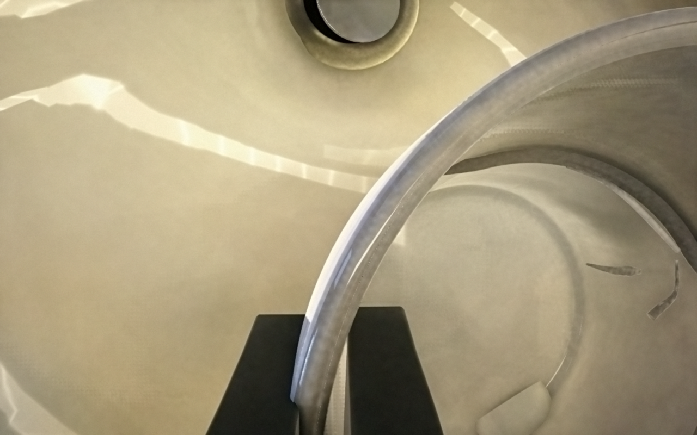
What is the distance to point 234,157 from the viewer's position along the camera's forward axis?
9.07 inches

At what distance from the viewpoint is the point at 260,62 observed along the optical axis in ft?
0.76

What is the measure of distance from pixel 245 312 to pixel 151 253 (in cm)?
4.8

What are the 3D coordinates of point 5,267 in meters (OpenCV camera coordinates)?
(-0.137, 0.020, 0.215)

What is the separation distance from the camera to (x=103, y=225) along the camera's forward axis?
0.736 feet

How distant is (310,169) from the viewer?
0.23 m

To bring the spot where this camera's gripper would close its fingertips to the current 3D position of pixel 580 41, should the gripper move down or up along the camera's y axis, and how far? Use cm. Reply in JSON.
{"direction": "up", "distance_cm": 3.9}

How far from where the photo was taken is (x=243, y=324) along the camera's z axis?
23.5 cm

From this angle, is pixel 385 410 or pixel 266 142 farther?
pixel 266 142

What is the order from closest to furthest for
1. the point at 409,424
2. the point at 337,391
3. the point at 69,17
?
the point at 409,424 < the point at 337,391 < the point at 69,17

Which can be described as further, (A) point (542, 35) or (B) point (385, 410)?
(A) point (542, 35)

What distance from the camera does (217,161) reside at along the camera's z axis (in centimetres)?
23.0

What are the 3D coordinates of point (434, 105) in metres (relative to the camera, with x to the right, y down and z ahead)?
(0.038, -0.050, 0.239)

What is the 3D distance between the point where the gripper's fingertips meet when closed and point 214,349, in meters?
0.17

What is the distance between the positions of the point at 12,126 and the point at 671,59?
229 mm

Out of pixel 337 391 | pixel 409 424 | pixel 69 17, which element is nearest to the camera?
pixel 409 424

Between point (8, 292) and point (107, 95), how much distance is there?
89 mm

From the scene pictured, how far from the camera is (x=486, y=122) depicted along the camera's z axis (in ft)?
0.16

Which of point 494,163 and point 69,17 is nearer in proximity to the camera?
point 494,163

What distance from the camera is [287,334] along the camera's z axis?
0.203 ft

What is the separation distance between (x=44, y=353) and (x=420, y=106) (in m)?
0.19

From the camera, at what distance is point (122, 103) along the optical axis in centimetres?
22.2

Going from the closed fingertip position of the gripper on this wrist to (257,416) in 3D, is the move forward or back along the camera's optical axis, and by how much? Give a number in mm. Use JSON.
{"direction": "back", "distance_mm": 27}

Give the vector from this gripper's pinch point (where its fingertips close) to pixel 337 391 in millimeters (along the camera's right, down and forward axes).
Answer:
(0, 6, 15)

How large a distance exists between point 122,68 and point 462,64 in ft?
0.48

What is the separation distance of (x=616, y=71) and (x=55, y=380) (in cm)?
23.2

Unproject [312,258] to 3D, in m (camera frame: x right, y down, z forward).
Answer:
(-0.016, 0.018, 0.237)
